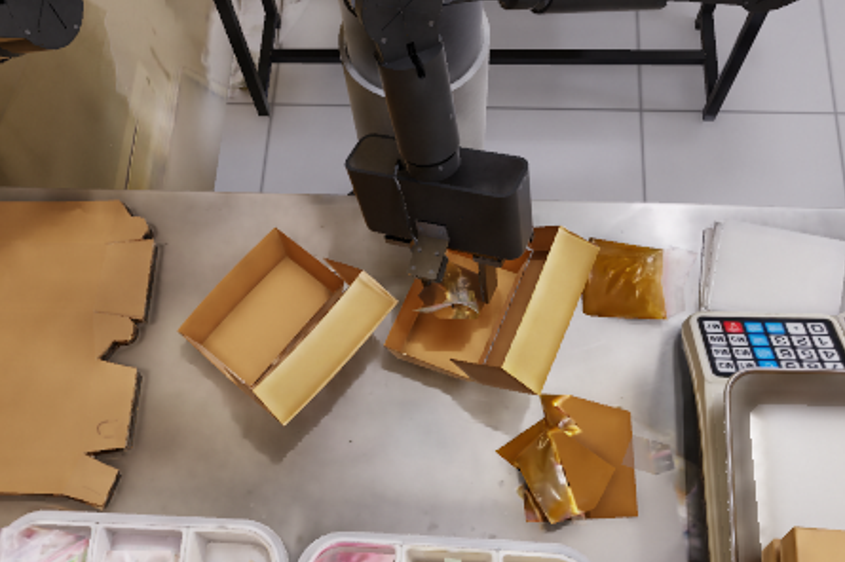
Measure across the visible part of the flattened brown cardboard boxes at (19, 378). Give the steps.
Real size ≈ 30.1 cm
Edge pixels: (5, 491), (43, 201)
Size in pixels = sqrt((43 - 5)^2 + (491 - 201)^2) = 292 px
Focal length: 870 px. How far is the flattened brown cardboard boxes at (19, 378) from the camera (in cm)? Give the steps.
Distance = focal length * real size / size in pixels = 870 * 30.1 / 292 = 89.7 cm
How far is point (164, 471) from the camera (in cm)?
82.3
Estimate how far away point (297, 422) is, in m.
0.831
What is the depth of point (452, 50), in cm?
94.0
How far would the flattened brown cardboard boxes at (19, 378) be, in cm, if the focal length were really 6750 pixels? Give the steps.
Distance = focal length * real size / size in pixels = 6750 * 30.1 / 292 = 695.8 cm
